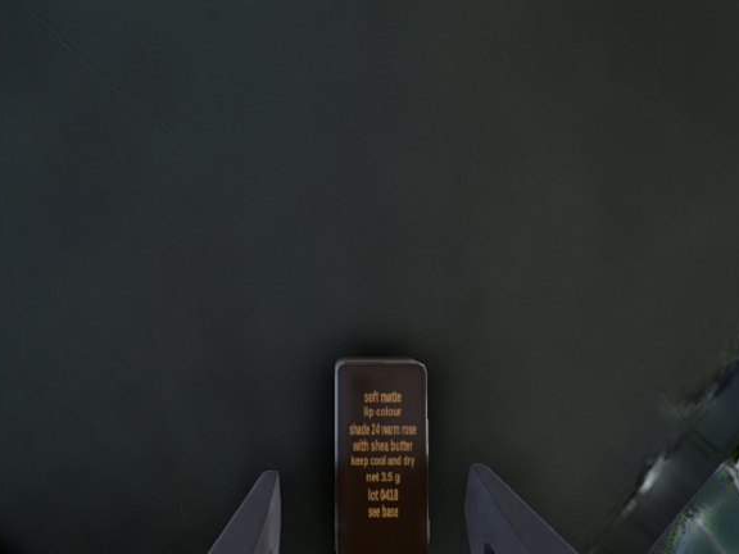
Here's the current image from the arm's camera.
Measured from the camera, the point at (698, 536) is 13 cm away.
From the lens, the point at (345, 366) is about 11 cm away.
As far as I can tell, the point at (391, 531) is 11 cm from the camera.
The z-distance from the camera to the point at (341, 484) is 11 cm.
